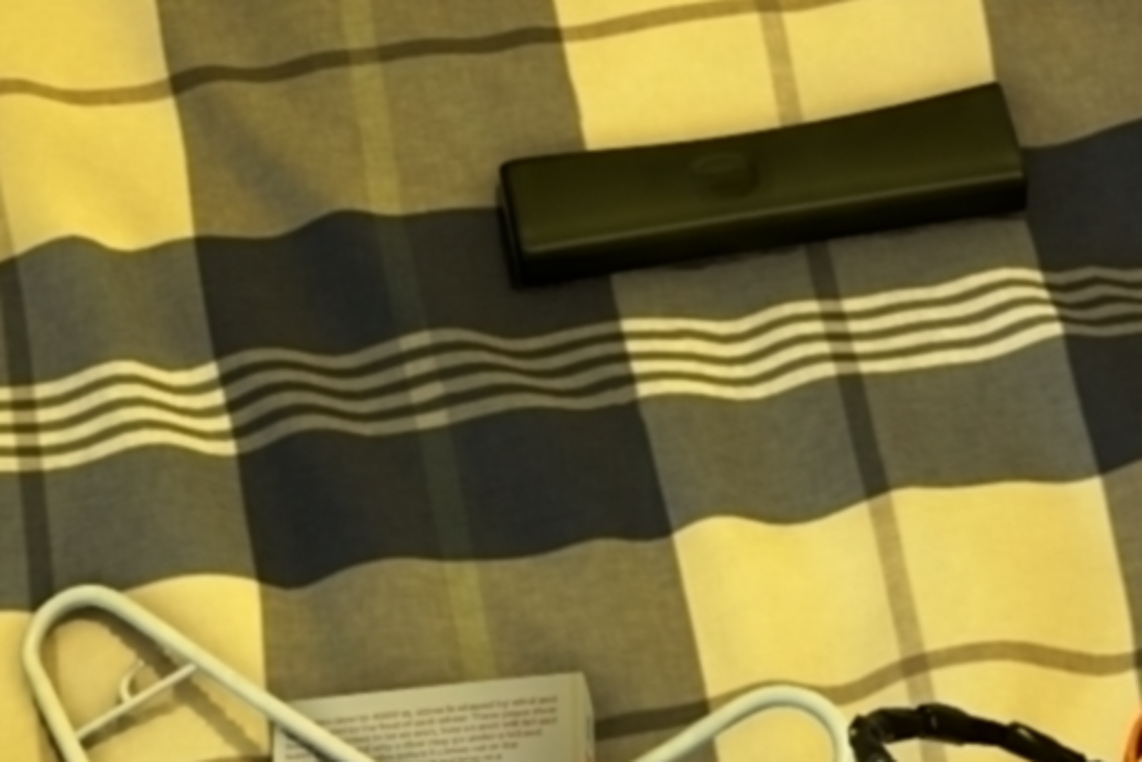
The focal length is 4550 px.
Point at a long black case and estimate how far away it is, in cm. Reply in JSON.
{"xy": [902, 160], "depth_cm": 166.1}
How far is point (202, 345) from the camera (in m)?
1.659
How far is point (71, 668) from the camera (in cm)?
158.6
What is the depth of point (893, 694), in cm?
152.8
